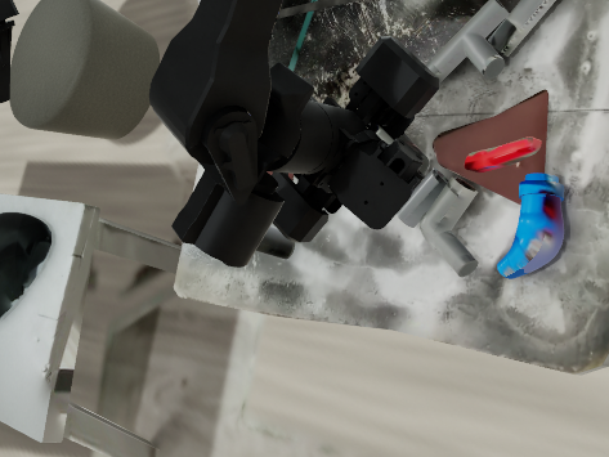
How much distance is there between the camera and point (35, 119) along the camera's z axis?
1.515m

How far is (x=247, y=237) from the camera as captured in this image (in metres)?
0.582

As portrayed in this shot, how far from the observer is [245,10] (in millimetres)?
481

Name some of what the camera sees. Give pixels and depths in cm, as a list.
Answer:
- blue pipe elbow (519, 261): 64.7 cm
- grey pipe tee (464, 46): 73.9 cm
- grey pipe elbow (444, 218): 71.3 cm

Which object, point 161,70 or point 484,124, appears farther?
point 484,124

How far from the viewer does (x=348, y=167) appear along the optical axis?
24.15 inches

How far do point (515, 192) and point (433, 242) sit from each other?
0.088 m

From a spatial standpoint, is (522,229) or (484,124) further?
(484,124)

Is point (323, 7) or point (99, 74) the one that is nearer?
point (323, 7)

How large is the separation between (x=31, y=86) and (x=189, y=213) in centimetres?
109.8

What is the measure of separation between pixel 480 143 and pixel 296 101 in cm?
25.6

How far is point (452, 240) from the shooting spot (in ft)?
2.335

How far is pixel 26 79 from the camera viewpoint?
157.1 centimetres

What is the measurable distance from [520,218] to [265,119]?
0.796ft

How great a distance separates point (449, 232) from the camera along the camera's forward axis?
0.720 meters

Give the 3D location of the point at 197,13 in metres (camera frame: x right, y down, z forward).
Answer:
(-0.067, -0.137, 0.504)

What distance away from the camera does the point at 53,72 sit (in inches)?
59.03

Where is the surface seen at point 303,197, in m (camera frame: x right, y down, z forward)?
(-0.001, -0.026, 0.670)
